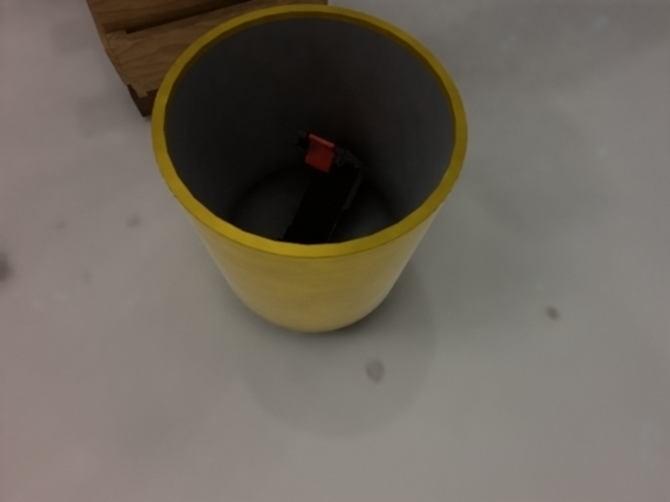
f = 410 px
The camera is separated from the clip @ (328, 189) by 0.16 metres.
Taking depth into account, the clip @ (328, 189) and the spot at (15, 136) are 0.15 metres apart.
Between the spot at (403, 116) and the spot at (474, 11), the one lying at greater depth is the spot at (474, 11).
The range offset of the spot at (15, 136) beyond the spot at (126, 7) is 0.03 metres.
